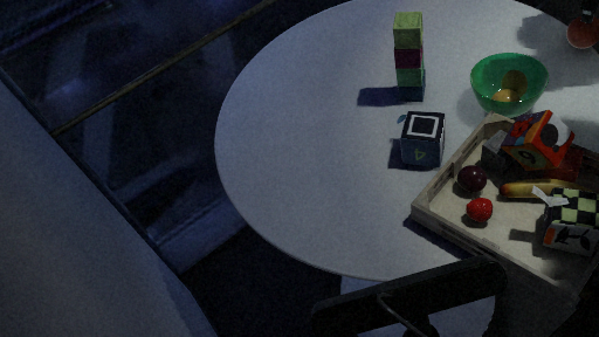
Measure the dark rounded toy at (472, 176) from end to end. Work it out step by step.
Real span ≈ 5.0 cm
Edges: (472, 165), (472, 191)
Span in the image = 191 - 165 = 26 px
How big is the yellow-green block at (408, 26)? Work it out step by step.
Real span ≈ 7.5 cm
Edges: (408, 11), (408, 48)
Span in the image = 48 - 11 = 37 px
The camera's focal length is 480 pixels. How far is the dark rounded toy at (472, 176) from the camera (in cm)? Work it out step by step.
Depth = focal length * real span / span in the image = 480 * 5.0 / 26 = 92.3 cm
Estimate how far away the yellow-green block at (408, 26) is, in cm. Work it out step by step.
Depth = focal length * real span / span in the image = 480 * 7.5 / 37 = 97.3 cm
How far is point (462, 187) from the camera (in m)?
0.932
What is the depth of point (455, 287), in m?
0.417
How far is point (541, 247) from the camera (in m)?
0.845
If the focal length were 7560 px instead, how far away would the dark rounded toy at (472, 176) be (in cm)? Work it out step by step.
Depth = focal length * real span / span in the image = 7560 * 5.0 / 26 = 1453.8 cm
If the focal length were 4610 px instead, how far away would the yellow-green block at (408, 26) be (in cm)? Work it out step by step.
Depth = focal length * real span / span in the image = 4610 * 7.5 / 37 = 934.5 cm
